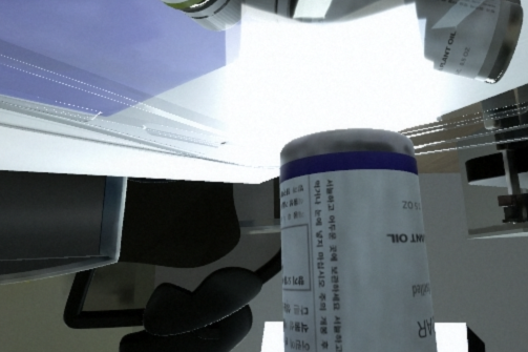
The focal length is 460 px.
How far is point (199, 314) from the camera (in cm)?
138.3
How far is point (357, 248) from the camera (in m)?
0.065
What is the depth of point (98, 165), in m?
0.442
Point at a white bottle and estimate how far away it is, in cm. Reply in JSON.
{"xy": [338, 183], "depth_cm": 6.8}
